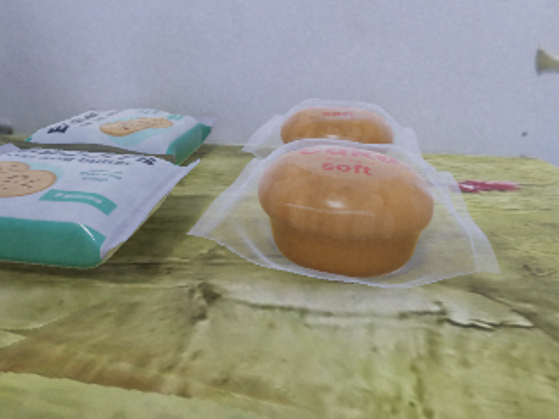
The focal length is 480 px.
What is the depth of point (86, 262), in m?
0.16
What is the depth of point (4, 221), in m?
0.16
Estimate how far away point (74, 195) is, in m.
0.17
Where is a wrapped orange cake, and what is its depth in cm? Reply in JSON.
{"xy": [431, 237], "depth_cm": 14.0}
